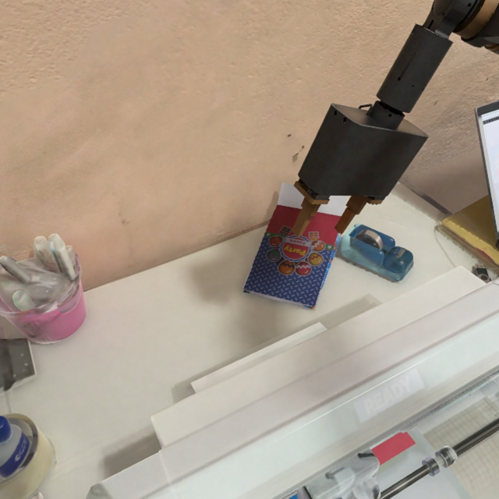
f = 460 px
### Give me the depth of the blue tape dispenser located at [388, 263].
750mm.

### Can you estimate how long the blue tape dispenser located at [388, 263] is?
123mm.

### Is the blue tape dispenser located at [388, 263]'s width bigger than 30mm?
Yes.

